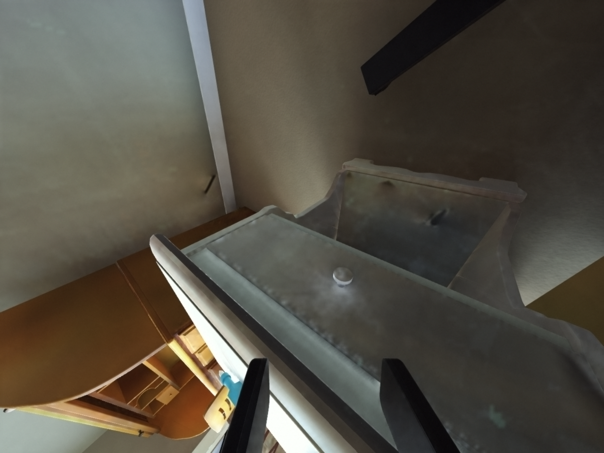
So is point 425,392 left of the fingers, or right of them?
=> Right.
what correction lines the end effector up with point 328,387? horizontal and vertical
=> 0.01 m right, 0.05 m down.
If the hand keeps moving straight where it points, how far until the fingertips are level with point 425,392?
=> 0.05 m.
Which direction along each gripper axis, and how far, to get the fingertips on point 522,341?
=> 0.19 m right, 0.06 m down, 0.08 m forward.
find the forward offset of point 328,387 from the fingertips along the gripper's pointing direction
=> 0.04 m.
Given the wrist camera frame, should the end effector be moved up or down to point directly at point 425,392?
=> Down.
